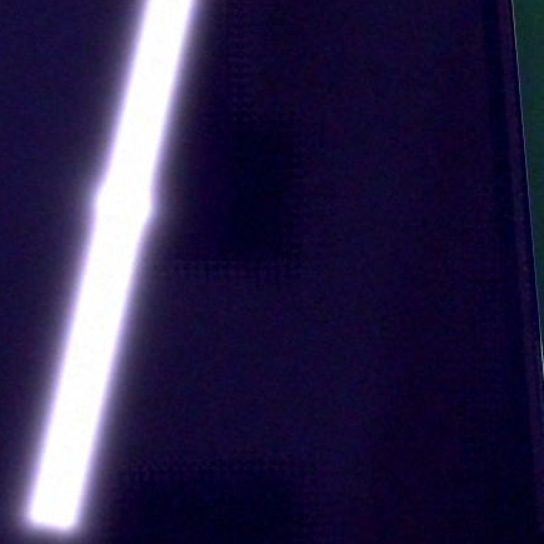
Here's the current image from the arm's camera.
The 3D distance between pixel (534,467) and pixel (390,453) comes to 1.5 cm.
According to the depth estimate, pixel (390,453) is 11.4 cm from the camera.
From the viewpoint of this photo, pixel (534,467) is 11.5 cm away.
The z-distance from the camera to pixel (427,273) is 11.9 cm.
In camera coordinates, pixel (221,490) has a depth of 11.2 cm.
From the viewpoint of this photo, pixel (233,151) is 12.0 cm away.
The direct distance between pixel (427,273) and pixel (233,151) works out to 2.5 cm.
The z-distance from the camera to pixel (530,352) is 11.8 cm.
